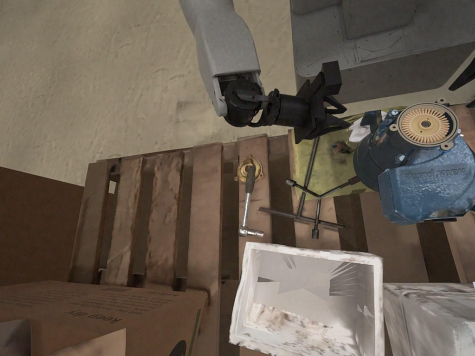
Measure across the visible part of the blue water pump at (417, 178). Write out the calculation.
Physical size ≈ 17.5 cm
Endpoints: (404, 109), (425, 219)
Apparent size = √((425 − 404)² + (219 − 109)²) = 112 px
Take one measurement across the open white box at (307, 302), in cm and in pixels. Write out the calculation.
Physical size ≈ 24.4 cm
Endpoints: (236, 296), (383, 309)
Apparent size = √((383 − 236)² + (309 − 296)²) = 148 px
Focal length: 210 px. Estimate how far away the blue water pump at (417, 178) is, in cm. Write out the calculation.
Depth = focal length × physical size ÷ apparent size = 210 × 17.5 ÷ 112 = 32.8 cm
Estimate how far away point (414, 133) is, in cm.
32.4
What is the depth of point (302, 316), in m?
0.45
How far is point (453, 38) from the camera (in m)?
0.56
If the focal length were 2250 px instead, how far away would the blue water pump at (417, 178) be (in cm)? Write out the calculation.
Depth = focal length × physical size ÷ apparent size = 2250 × 17.5 ÷ 112 = 351.6 cm
